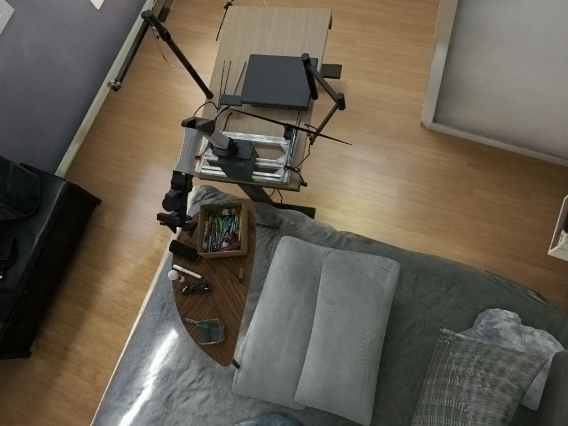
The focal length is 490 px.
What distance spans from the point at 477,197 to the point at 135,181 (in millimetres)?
2350

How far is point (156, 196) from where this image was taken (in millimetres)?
3463

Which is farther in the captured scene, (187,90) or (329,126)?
(187,90)

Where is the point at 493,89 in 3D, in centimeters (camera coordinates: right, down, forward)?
(110.6, -65.2, 256.2)

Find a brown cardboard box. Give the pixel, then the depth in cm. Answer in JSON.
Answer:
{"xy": [201, 237], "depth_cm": 218.6}

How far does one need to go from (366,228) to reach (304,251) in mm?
757

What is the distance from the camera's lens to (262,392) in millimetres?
2364

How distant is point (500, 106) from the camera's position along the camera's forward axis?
8.790 ft

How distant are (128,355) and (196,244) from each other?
90.9 cm

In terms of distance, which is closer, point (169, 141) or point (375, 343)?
point (375, 343)

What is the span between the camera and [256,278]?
2.65 metres

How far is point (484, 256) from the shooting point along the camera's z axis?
292.1 centimetres

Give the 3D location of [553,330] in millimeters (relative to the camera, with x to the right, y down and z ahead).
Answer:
(1285, 563, 2315)

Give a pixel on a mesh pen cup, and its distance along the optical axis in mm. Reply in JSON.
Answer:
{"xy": [218, 333], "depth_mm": 2109}

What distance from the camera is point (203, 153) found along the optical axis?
255.5cm

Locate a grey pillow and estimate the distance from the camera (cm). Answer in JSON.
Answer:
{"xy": [344, 330], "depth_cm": 221.8}

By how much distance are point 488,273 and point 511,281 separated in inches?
4.47

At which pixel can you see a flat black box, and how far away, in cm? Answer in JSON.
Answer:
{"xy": [263, 82], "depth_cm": 256.8}

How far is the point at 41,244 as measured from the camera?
306.8 centimetres

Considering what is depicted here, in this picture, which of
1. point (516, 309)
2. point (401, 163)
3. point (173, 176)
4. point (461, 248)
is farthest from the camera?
point (401, 163)

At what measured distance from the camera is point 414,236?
3.03 meters

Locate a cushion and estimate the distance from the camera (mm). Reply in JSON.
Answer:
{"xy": [482, 399], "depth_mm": 1913}
